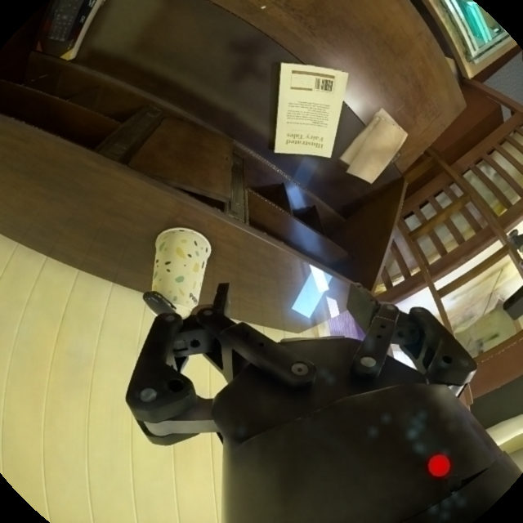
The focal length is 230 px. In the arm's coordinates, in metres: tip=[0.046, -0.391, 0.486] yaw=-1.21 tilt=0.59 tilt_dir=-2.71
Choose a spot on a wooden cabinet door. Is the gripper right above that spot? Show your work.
Wooden cabinet door: at (193, 163)
Going straight down, the gripper lands at: (257, 118)
Error right in the image: about -0.107 m
Error up in the image: about -0.020 m
Image right, in the arm's axes = (cos(yaw), sin(yaw)) = (cos(-1.21), sin(-1.21)) = (0.353, -0.936)
Image up, in the arm's axes = (-sin(yaw), cos(yaw)) = (0.936, 0.353)
Move = error right * image right + error up * image up = -0.107 * (0.353, -0.936) + (-0.020) * (0.936, 0.353) = (-0.056, 0.093) m
Goal = tip + move = (0.046, -0.391) + (-0.056, 0.093) = (-0.010, -0.298) m
Distance to move = sqrt((-0.056)^2 + 0.093^2) = 0.109 m
Lined up (within 0.02 m)? 0.109 >= 0.02, so no
